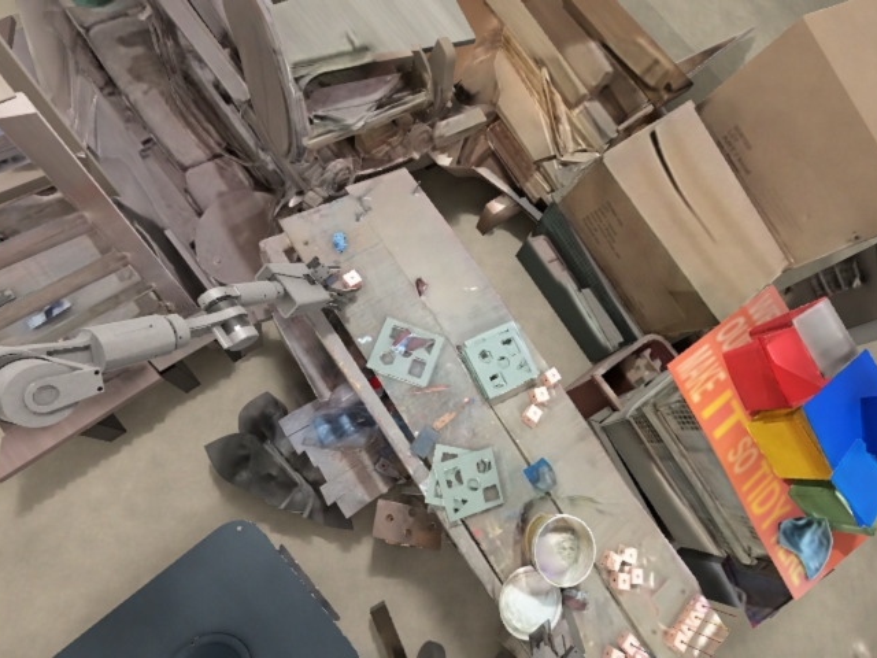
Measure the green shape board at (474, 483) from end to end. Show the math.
Physical size ≈ 12.3 cm
Edge pixels: (441, 492), (498, 477)
Size in the image = √((498 - 441)² + (492 - 477)²) = 59 px
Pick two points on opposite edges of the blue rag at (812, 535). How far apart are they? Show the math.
Physical size ≈ 9.5 cm
Edge pixels: (794, 552), (827, 522)
Size in the image = √((827 - 794)² + (552 - 522)²) = 45 px
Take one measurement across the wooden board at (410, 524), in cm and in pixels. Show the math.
Physical size ≈ 17.5 cm
Edge pixels: (375, 517), (442, 532)
Size in the image = √((442 - 375)² + (532 - 517)²) = 69 px
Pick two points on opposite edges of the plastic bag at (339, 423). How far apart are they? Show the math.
Physical size ≈ 11.4 cm
Edge pixels: (339, 407), (339, 451)
Size in the image = 451 - 407 = 44 px
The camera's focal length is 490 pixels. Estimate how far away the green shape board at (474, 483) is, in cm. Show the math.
Depth = focal length · physical size / size in the image = 490 · 12.3 / 59 = 102.2 cm
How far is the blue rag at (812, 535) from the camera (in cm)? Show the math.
Depth = focal length · physical size / size in the image = 490 · 9.5 / 45 = 103.4 cm
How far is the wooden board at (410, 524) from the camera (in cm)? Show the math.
Depth = focal length · physical size / size in the image = 490 · 17.5 / 69 = 124.3 cm
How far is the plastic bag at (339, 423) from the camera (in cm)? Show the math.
Depth = focal length · physical size / size in the image = 490 · 11.4 / 44 = 127.0 cm
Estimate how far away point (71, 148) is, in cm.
106.2
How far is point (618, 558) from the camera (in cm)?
103.5
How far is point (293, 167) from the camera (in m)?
1.23
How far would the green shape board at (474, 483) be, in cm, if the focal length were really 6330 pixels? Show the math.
Depth = focal length · physical size / size in the image = 6330 · 12.3 / 59 = 1319.6 cm
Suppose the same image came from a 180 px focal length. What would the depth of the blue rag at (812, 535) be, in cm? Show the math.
Depth = focal length · physical size / size in the image = 180 · 9.5 / 45 = 38.0 cm
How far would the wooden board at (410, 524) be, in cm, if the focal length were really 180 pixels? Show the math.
Depth = focal length · physical size / size in the image = 180 · 17.5 / 69 = 45.7 cm
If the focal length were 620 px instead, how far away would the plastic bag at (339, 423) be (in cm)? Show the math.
Depth = focal length · physical size / size in the image = 620 · 11.4 / 44 = 160.6 cm
